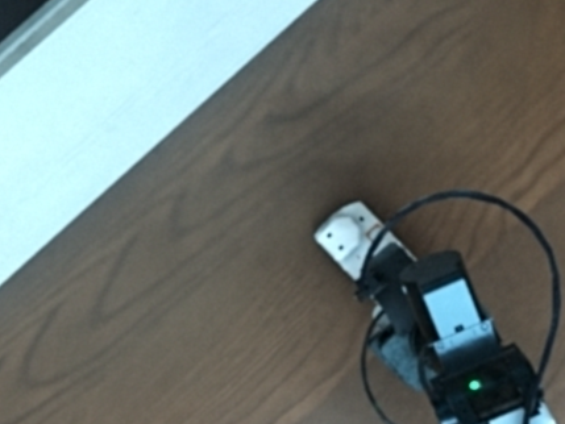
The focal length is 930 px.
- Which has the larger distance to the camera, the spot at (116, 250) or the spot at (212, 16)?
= spot at (116, 250)
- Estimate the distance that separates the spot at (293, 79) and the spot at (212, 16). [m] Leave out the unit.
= 0.183
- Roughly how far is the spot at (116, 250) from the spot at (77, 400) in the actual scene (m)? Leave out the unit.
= 0.177
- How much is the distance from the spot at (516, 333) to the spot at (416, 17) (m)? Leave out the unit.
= 0.386
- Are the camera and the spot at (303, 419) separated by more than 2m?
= no
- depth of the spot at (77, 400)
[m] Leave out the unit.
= 1.067
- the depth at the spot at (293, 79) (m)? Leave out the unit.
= 1.100
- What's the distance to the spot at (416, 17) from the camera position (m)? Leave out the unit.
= 1.096
